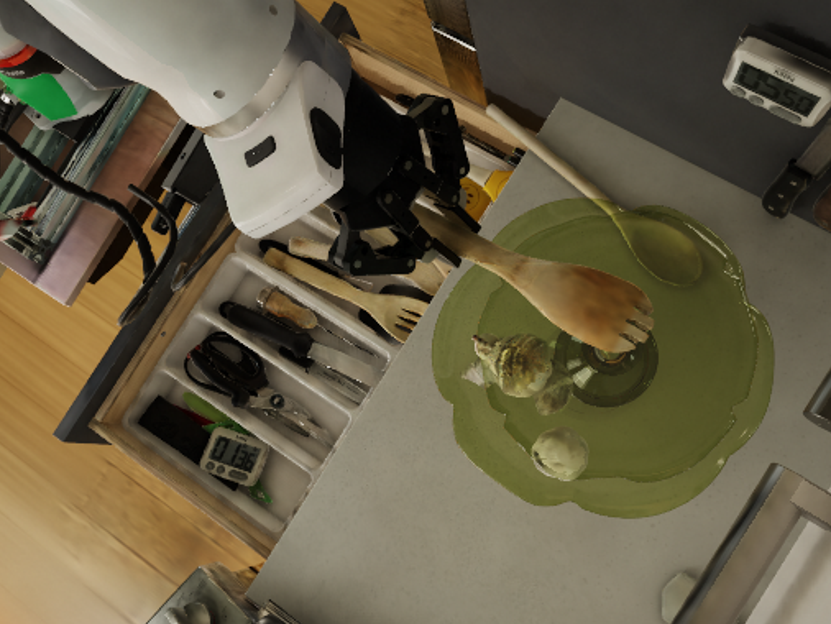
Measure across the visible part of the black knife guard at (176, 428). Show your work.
Actual size ≈ 10.1 cm
Endpoints: (148, 408), (205, 449)
Size in the image = √((205 - 148)² + (449 - 408)²) = 70 px
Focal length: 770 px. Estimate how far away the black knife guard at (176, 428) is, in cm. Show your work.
Depth = focal length × actual size / size in the image = 770 × 10.1 / 70 = 111.1 cm
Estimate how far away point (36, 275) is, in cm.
117.9
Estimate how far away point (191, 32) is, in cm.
35.3
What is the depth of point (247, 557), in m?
1.821
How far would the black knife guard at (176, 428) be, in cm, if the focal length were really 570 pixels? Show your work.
Depth = focal length × actual size / size in the image = 570 × 10.1 / 70 = 82.2 cm
